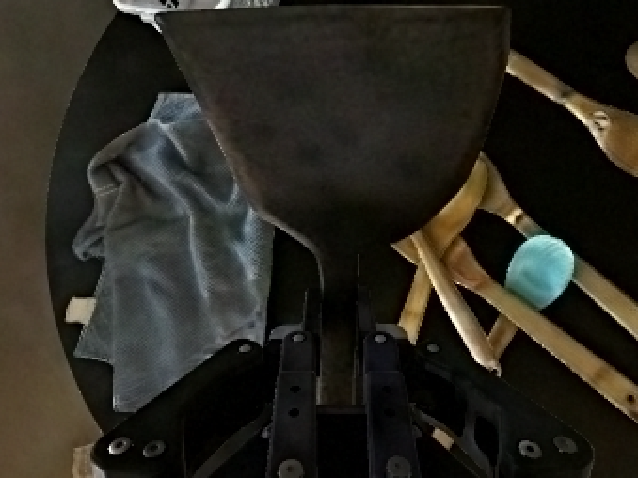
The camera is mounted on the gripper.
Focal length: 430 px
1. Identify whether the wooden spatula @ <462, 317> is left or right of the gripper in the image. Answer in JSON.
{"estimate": "right"}
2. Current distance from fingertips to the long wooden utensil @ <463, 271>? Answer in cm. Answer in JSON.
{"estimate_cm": 30.4}
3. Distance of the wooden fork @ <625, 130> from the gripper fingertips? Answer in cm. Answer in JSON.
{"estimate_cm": 44.0}
